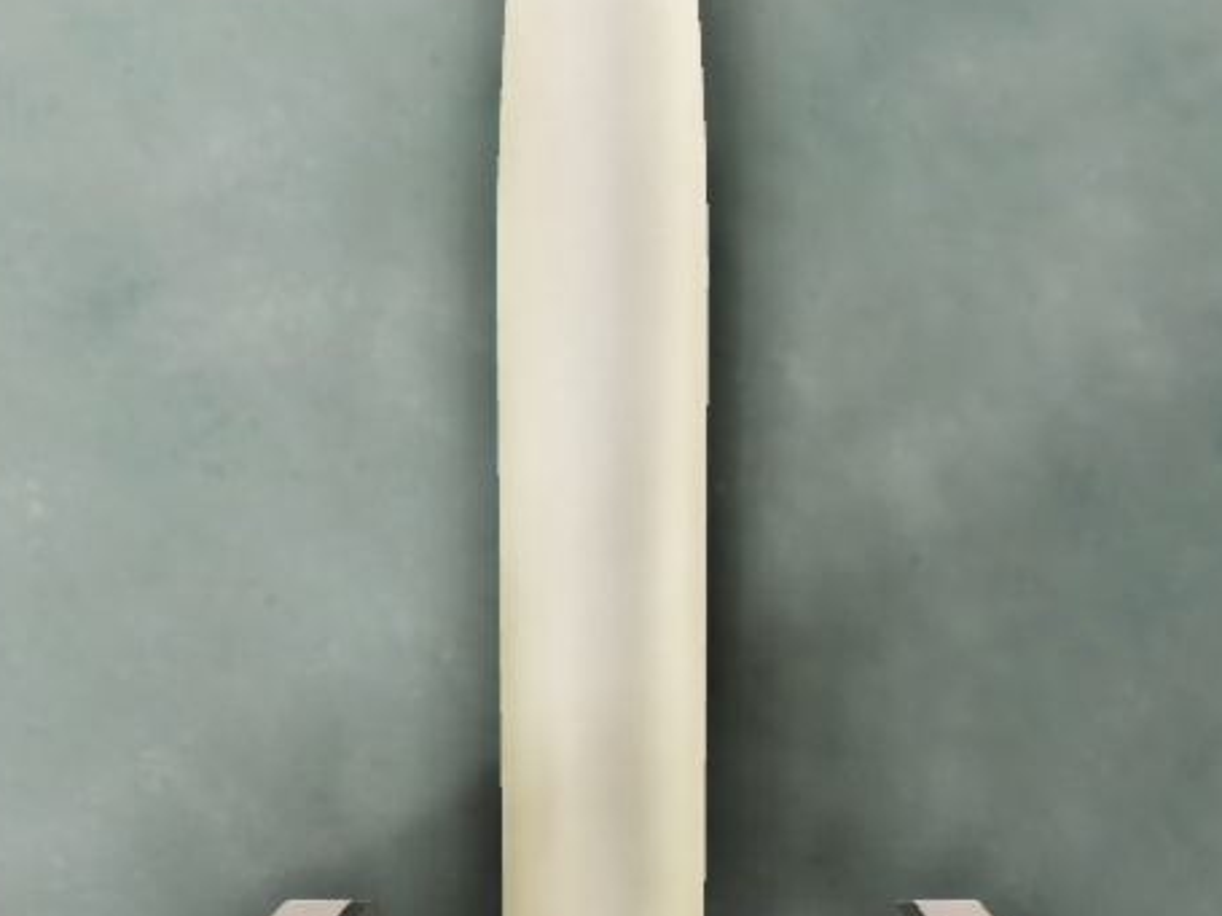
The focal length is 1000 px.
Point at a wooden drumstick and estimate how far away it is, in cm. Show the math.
Location: (584, 885)
Opposite edges: (499, 572), (706, 572)
Apparent span = 706 - 499 = 207 px
Actual span: about 1.6 cm
Depth = focal length * actual span / apparent span = 1000 * 1.6 / 207 = 7.7 cm
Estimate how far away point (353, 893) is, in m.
0.089
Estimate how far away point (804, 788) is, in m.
0.089
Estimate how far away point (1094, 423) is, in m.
0.087
